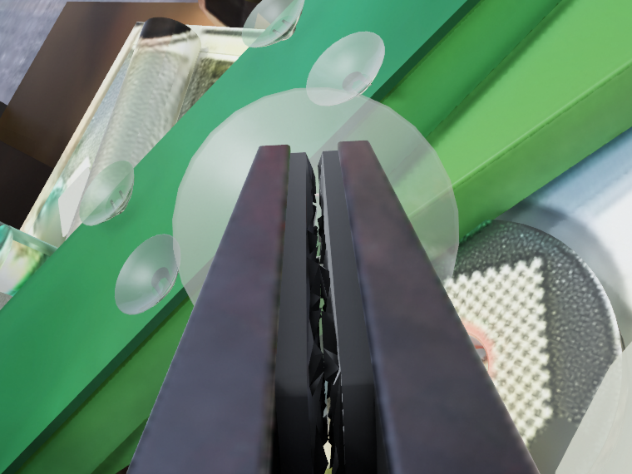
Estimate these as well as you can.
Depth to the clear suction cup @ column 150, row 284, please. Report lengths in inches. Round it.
14

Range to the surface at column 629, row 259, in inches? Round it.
13

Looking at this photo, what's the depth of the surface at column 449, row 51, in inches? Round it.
13

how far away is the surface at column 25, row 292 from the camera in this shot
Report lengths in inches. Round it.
16

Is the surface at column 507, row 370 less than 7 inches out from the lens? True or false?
False

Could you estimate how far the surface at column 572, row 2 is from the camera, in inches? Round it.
14

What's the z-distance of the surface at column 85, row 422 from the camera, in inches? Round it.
14

